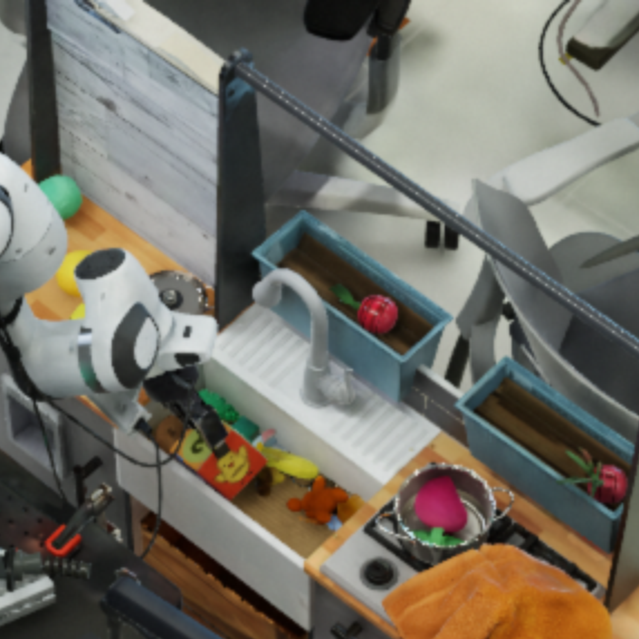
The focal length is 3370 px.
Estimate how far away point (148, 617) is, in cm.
379.6
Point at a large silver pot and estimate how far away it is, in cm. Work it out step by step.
Position in the image: (477, 492)
Endpoints: (413, 555), (473, 471)
Span in pixels = sqrt((473 - 413)^2 + (555 - 471)^2) = 103 px
Physical span ≈ 13.4 cm
Depth = focal length * physical span / span in pixels = 3370 * 13.4 / 103 = 438.4 cm
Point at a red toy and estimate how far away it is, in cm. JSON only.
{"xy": [380, 316], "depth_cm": 436.5}
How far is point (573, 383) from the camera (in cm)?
430.2
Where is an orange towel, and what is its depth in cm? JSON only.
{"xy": [521, 620], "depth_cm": 417.1}
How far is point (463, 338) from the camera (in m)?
4.79
